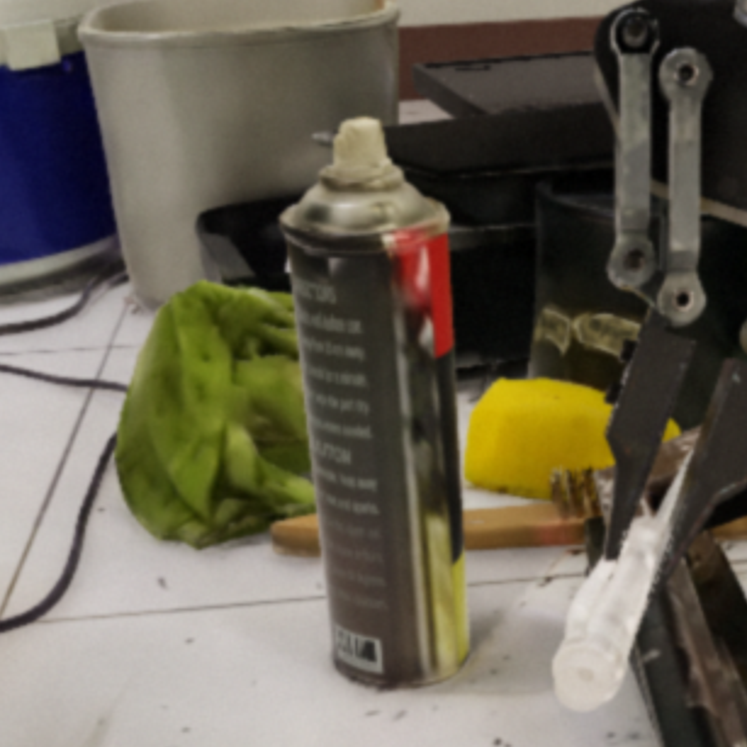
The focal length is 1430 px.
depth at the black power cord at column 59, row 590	714 mm
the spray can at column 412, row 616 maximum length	238 mm
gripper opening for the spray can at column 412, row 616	62 mm
